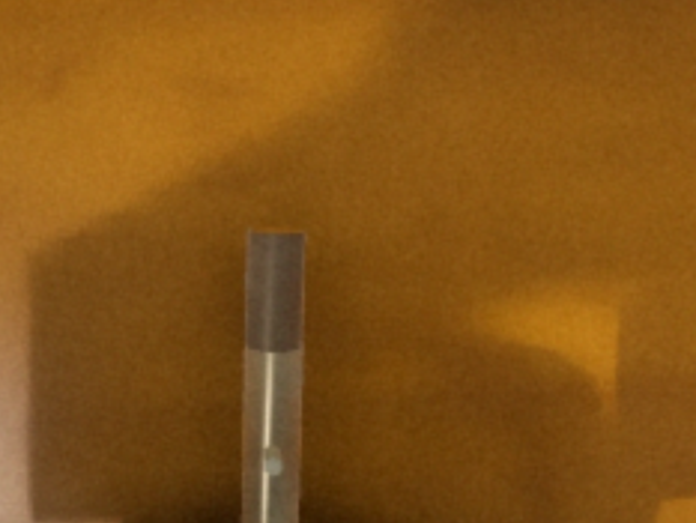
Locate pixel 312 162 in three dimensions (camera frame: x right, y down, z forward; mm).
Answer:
(-7, -18, 137)

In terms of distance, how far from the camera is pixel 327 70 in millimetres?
135

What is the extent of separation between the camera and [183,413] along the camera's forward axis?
0.461ft

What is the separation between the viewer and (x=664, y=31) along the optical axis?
0.142 m

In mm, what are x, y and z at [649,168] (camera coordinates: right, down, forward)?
(53, -17, 145)

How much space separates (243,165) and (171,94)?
18mm

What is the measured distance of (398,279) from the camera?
0.142 m

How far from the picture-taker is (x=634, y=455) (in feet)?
0.500

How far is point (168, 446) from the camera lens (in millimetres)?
141

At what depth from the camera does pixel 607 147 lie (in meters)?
0.144

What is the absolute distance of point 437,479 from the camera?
0.148 metres

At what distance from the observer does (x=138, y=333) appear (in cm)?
13.7

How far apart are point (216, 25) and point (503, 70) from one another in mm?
51

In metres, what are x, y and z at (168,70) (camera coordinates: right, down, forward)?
(-0.032, -0.034, 0.132)

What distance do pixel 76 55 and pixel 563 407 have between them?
110mm
